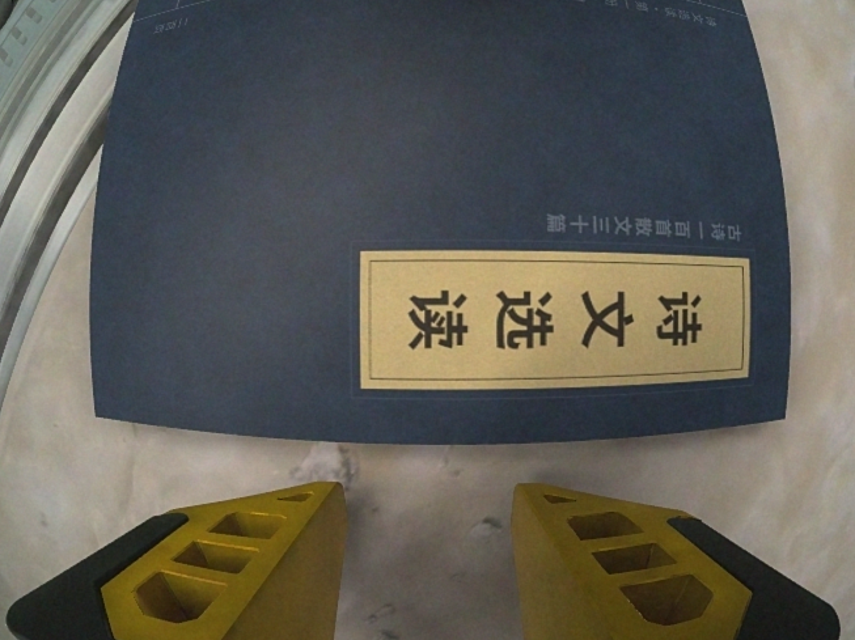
1. left shift needed to align gripper with the dark blue book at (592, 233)? True or false?
false
2. Find the gripper displacement, left-right and up-down in the camera view, that aligns it with pixel (59, 233).
left: 11.7 cm / up: 5.7 cm
3. Lateral offset, tool tip to pixel (110, 216)?
left: 8.3 cm
4. How much further along its pointing direction must the tool tip go to reach the level of pixel (110, 216)?
about 2.4 cm
5. Should the hand be moved left or right to match up with pixel (562, 401)?
right
6. In gripper-forward terms, how far away is the dark blue book from the tips?
about 2.0 cm
7. Determine the axial distance between the fingertips and pixel (59, 233).
about 3.5 cm
